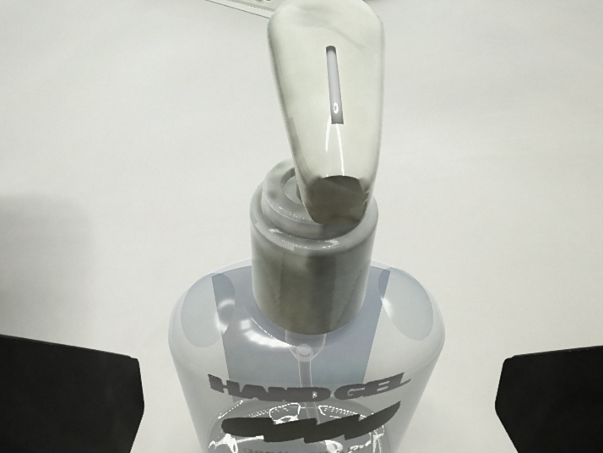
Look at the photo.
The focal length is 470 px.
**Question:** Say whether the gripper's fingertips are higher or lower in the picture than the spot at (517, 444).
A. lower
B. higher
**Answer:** B

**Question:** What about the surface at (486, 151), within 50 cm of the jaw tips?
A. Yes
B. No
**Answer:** A

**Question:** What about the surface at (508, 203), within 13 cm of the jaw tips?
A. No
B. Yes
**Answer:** A

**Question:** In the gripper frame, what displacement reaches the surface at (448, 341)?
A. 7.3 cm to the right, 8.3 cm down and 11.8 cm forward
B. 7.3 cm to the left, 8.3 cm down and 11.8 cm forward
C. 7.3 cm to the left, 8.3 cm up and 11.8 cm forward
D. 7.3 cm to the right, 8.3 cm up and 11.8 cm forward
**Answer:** A

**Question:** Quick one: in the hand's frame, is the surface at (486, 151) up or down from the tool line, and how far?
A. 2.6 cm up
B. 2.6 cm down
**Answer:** B

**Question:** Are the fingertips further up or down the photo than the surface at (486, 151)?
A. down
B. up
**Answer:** A

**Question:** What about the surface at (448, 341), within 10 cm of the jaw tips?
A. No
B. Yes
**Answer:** A

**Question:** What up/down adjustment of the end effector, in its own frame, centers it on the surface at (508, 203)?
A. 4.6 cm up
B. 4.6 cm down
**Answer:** B

